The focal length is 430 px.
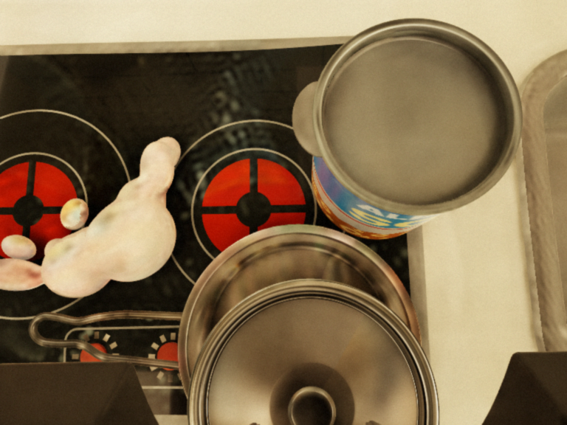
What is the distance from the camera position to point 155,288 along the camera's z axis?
20.8 cm

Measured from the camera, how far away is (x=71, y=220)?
20.0 cm

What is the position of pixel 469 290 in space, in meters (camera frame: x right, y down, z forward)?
(0.088, 0.037, 0.205)

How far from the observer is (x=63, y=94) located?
0.748 ft

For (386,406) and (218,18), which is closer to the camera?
(386,406)

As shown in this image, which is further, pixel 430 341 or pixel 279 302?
pixel 430 341

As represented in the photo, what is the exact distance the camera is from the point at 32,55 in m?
0.23

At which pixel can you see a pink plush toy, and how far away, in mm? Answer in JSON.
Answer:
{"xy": [145, 246], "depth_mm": 184}

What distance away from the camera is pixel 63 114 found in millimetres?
226

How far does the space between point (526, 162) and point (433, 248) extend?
61mm

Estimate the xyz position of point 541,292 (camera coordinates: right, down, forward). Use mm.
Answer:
(119, 37, 199)

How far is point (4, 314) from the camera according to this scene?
0.21 metres

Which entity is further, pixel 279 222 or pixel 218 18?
pixel 218 18

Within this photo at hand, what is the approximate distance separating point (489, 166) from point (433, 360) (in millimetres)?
106

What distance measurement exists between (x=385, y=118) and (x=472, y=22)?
0.13 meters

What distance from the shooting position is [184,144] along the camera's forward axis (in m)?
0.22

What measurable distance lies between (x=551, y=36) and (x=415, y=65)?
0.13m

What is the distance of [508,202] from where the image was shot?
0.21m
